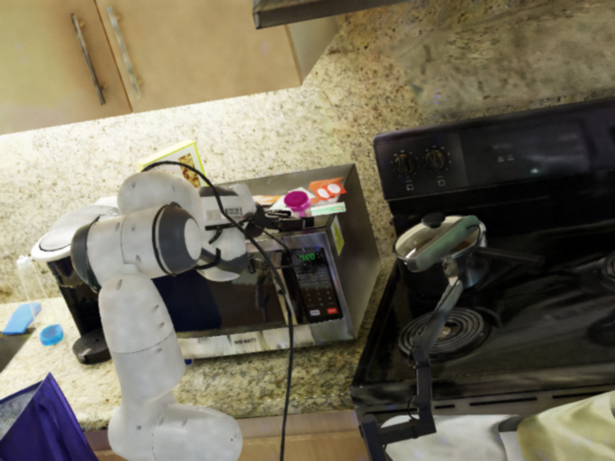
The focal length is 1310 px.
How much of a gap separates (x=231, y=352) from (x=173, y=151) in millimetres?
463

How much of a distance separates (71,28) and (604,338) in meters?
1.253

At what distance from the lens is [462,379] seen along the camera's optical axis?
248.9 centimetres

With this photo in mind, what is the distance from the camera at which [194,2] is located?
8.635 ft

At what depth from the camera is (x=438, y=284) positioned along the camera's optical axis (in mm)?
2775

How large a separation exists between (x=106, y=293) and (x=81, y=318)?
3.680 feet

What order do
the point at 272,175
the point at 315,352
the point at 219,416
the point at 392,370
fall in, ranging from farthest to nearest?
the point at 272,175 > the point at 315,352 > the point at 392,370 > the point at 219,416

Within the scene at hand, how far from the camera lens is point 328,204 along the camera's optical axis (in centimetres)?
282.7

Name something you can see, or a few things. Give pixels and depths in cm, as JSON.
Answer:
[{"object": "blue oval disc", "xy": [49, 331], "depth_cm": 321.1}]

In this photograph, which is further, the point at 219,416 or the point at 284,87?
the point at 284,87

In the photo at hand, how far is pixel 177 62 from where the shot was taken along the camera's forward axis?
2.706 metres

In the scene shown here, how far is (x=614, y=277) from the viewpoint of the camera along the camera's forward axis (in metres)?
2.680

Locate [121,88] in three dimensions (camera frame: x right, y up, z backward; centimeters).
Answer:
(-39.4, 30.0, -276.8)

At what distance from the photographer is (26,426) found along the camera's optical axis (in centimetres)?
260.2

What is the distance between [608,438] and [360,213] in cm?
86.6

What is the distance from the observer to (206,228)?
247.6 centimetres

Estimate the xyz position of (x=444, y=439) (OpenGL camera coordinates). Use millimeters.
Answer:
(258, -394, -2463)

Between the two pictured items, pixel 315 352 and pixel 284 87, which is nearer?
pixel 284 87
